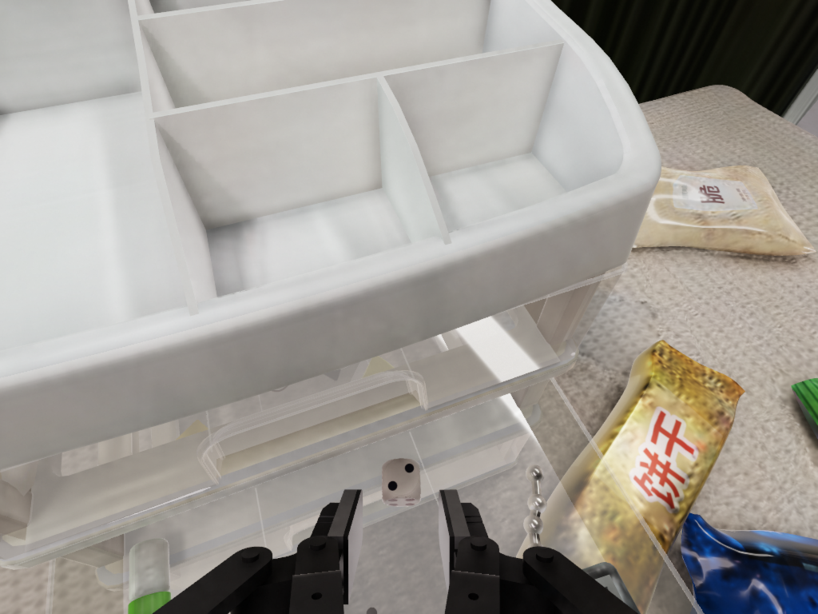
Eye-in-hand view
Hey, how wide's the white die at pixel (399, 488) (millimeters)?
17 mm
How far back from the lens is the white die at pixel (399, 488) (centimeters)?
20 cm
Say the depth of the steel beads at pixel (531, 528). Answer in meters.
0.20 m
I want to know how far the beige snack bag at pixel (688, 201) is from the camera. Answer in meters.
0.40 m
